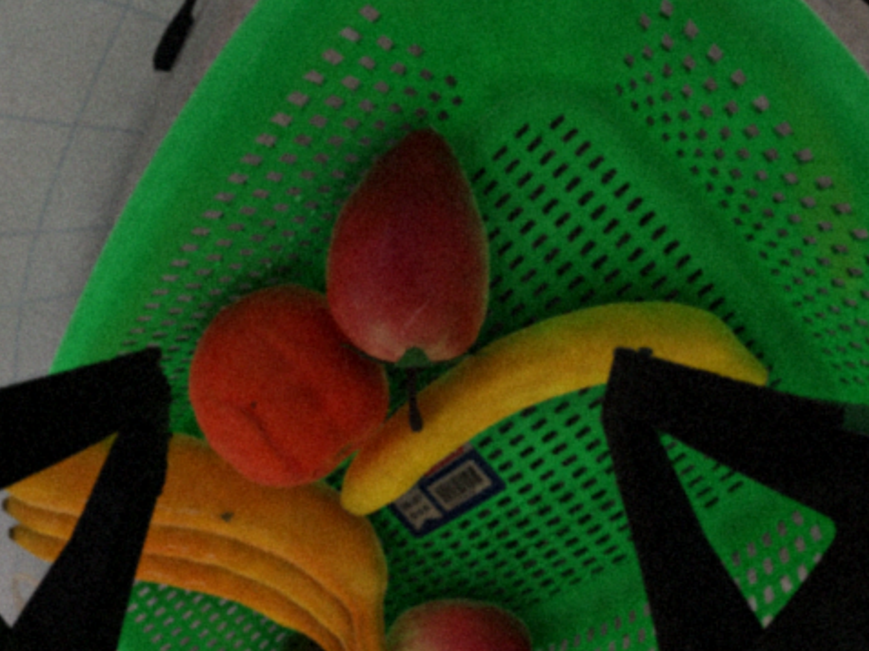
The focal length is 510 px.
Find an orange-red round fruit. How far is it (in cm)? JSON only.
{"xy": [291, 362], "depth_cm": 15.8}
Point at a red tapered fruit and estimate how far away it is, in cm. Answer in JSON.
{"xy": [391, 250], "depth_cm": 14.5}
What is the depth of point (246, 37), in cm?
10.8
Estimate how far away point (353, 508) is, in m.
0.199
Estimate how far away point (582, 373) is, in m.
0.152
